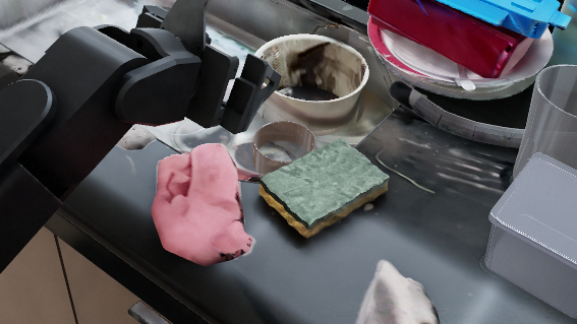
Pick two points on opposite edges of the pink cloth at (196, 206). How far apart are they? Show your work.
True size ≈ 8.1 cm
Edge pixels: (152, 216), (239, 197)
Size in pixels = √((239 - 152)² + (216 - 197)²) = 89 px
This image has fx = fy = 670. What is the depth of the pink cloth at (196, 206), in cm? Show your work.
Depth = focal length · true size / size in pixels = 670 · 8.1 / 89 = 61.0 cm
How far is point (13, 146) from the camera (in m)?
0.42
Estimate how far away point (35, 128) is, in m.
0.42
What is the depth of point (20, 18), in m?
0.99
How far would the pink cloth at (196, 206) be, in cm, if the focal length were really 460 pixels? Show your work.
Depth = focal length · true size / size in pixels = 460 · 8.1 / 89 = 41.9 cm
